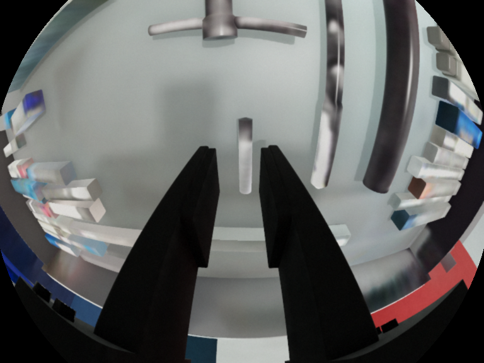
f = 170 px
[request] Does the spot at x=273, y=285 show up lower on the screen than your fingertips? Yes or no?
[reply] Yes.
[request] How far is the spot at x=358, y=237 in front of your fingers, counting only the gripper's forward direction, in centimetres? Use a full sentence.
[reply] The remaining forward travel before the fingers are even with the spot at x=358, y=237 is 1.4 centimetres.
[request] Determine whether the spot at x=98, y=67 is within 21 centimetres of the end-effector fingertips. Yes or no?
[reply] yes
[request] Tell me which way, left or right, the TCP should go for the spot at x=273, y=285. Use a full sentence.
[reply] To center on the spot at x=273, y=285, the arm must translate right.
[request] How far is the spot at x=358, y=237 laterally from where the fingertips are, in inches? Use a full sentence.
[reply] Seen from the wrist camera, the spot at x=358, y=237 is offset from the fingertips by 4.2 inches right.
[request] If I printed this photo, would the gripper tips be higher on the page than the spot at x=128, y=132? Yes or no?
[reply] No.
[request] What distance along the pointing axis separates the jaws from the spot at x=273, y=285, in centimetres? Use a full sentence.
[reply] The axial distance from the jaws to the spot at x=273, y=285 is 0.5 centimetres.
